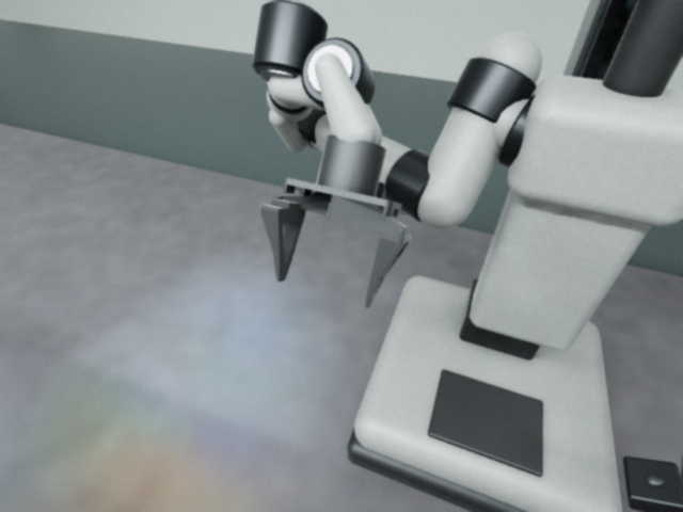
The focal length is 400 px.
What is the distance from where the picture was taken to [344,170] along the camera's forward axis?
1.151 ft

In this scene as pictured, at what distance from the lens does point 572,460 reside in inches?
28.18

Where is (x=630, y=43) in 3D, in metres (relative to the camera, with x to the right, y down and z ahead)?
(0.296, -0.218, 0.414)

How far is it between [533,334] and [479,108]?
38.5 cm

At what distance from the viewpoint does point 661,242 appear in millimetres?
1511

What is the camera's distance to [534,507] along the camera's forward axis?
0.69 metres

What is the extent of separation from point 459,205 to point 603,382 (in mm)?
607

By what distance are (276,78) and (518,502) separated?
2.516ft

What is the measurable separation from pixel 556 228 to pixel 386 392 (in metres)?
0.45

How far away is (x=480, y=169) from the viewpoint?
513 millimetres

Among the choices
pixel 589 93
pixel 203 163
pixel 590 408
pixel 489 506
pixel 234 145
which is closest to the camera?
pixel 589 93

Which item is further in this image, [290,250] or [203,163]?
[203,163]

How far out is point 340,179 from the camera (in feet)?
1.16

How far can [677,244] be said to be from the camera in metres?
1.50

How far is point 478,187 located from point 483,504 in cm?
59.5

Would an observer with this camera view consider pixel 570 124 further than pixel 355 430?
No

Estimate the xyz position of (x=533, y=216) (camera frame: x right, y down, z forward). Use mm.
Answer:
(255, -53, 539)

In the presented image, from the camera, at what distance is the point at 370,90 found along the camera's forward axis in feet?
1.23

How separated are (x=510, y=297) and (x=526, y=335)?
0.289 ft

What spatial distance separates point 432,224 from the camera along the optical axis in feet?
1.81

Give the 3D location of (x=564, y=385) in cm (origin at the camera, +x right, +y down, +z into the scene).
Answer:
(45.5, 26.5, 82.7)

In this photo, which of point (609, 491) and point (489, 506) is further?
point (489, 506)

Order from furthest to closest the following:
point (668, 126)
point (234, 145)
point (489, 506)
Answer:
point (234, 145) > point (489, 506) > point (668, 126)
